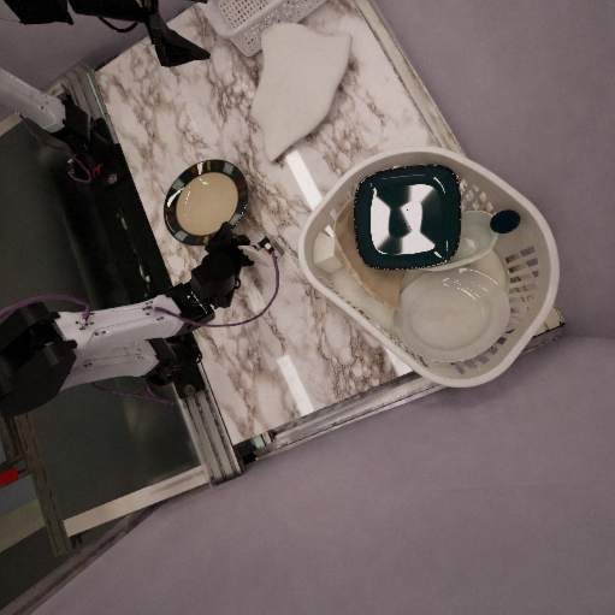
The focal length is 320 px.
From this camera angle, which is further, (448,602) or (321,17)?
(321,17)

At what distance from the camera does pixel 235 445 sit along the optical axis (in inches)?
29.75

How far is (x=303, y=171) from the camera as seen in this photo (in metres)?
0.76

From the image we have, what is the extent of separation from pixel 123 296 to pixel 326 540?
0.76 metres

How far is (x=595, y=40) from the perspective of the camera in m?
0.34

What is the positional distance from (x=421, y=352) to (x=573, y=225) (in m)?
0.30

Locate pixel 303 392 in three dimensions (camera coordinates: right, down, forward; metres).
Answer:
(-0.008, 0.194, 0.718)

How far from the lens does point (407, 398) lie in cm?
71.3

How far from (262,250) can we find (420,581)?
516 millimetres

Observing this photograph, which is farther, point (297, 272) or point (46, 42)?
point (46, 42)

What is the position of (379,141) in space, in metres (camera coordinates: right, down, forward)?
(0.165, -0.380, 0.725)

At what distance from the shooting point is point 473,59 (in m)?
0.53

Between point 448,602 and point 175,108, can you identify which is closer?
point 448,602

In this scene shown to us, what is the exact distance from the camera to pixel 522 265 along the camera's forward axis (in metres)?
0.66

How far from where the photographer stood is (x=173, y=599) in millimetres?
357

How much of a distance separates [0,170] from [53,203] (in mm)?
239

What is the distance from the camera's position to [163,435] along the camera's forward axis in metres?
0.78
